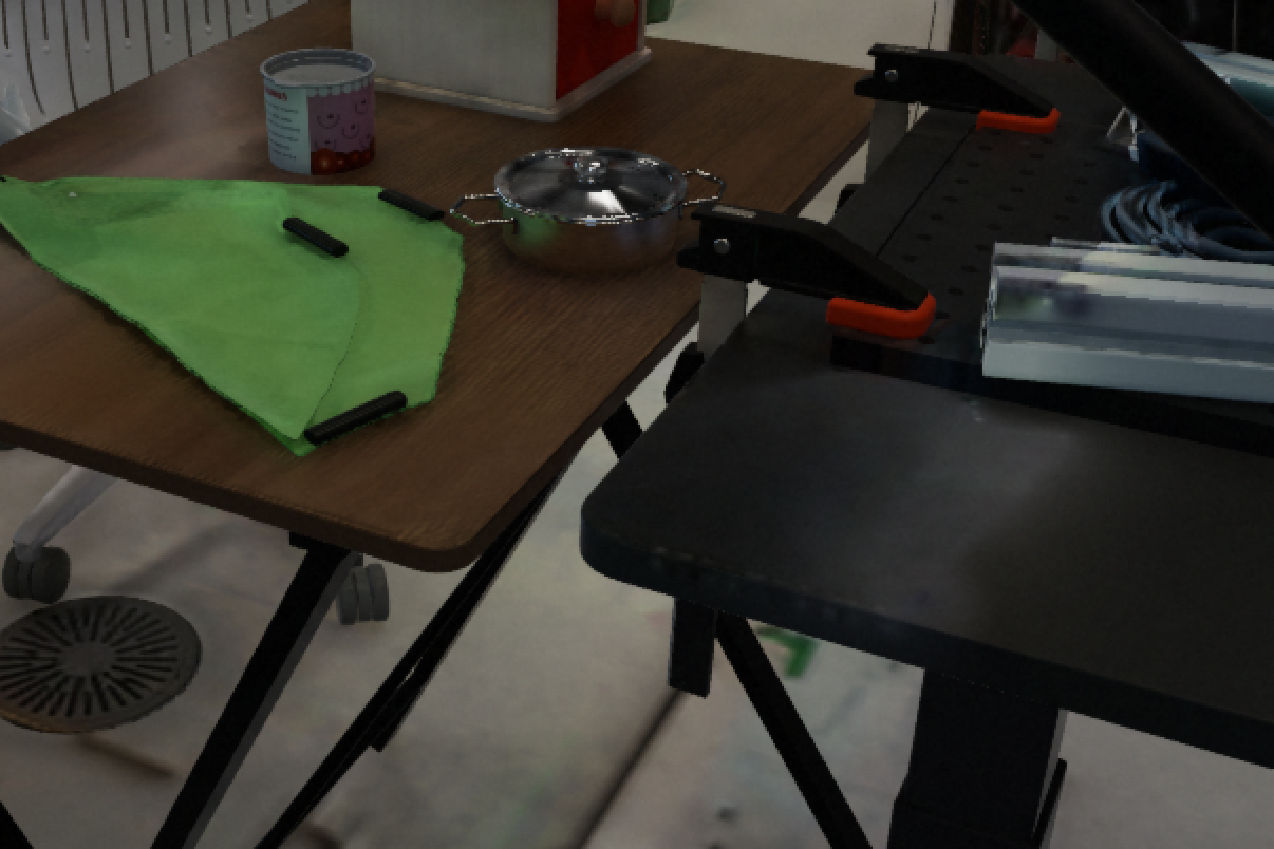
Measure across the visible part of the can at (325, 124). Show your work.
Physical span: about 6.1 cm
Endpoints: (266, 127), (373, 123)
Apparent span = sqrt((373 - 266)^2 + (127 - 123)^2) = 107 px
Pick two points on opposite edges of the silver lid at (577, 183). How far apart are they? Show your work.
Physical span: about 9.7 cm
Endpoints: (494, 183), (686, 183)
Apparent span = 686 - 494 = 192 px
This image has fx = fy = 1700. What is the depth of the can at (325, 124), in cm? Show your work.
Distance from the camera = focal length * physical span / apparent span = 1700 * 6.1 / 107 = 96.9 cm
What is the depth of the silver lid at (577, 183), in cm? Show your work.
Distance from the camera = focal length * physical span / apparent span = 1700 * 9.7 / 192 = 85.9 cm
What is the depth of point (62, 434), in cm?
71.7
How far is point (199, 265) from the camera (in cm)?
84.2
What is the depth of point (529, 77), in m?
1.038
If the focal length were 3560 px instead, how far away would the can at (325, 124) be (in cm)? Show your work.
Distance from the camera = focal length * physical span / apparent span = 3560 * 6.1 / 107 = 203.0 cm
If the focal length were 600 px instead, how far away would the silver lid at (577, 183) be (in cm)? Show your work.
Distance from the camera = focal length * physical span / apparent span = 600 * 9.7 / 192 = 30.3 cm
